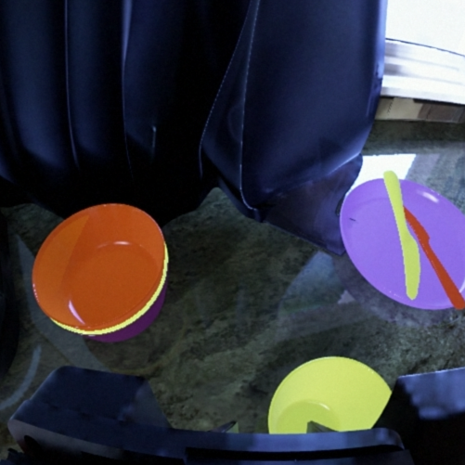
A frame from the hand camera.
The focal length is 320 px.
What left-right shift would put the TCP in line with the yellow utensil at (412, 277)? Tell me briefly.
147 millimetres right, roughly.
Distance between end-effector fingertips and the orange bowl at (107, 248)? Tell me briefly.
About 236 millimetres from the orange bowl at (107, 248).
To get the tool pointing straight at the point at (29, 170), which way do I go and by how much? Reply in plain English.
325 millimetres left and 118 millimetres up to line up with the point at (29, 170).
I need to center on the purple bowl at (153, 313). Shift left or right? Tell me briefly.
Left for the purple bowl at (153, 313).
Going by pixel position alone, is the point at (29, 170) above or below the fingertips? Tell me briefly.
The point at (29, 170) appears above the fingertips in the 2D image.
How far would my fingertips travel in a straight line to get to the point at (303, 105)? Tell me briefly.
277 millimetres from the fingertips.
